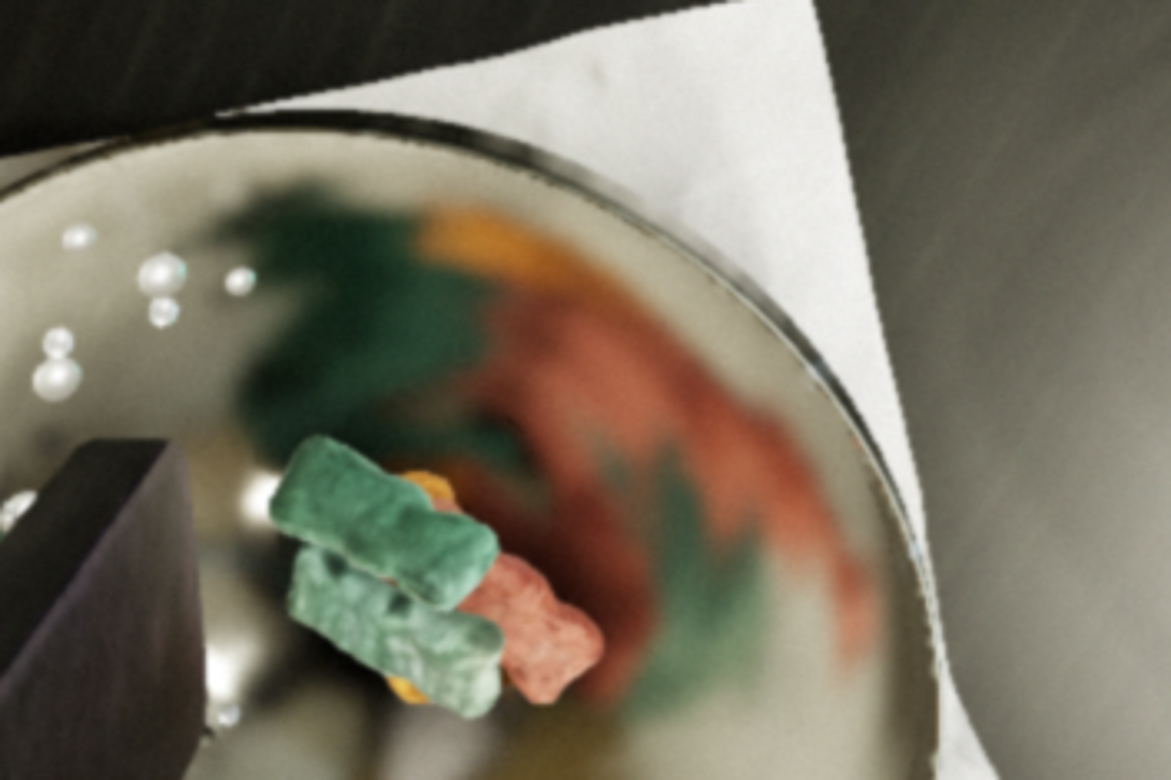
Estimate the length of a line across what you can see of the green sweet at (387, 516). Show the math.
Physical size ~ 1.1 cm
Endpoints: (361, 566), (407, 480)
Size in the image = sqrt((407 - 361)**2 + (566 - 480)**2) = 98 px
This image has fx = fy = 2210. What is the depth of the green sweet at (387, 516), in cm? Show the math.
Distance = focal length * physical size / size in the image = 2210 * 1.1 / 98 = 24.8 cm
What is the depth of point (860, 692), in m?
0.25
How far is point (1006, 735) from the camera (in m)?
0.29
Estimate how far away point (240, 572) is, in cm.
27.7
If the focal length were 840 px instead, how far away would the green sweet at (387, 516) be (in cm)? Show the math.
Distance = focal length * physical size / size in the image = 840 * 1.1 / 98 = 9.4 cm
